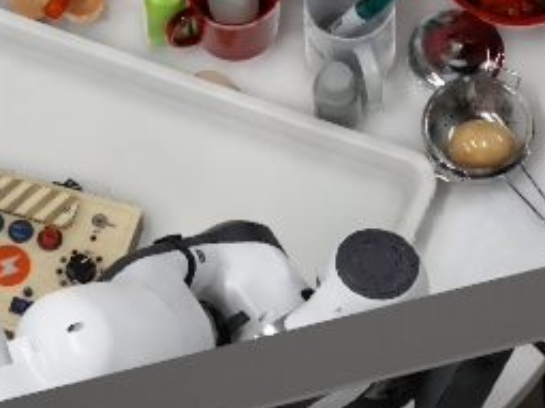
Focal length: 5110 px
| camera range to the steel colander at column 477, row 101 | 15.2 feet. |
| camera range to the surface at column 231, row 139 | 15.2 feet. |
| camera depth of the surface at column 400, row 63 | 15.3 feet. |
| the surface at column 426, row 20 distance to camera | 15.4 feet. |
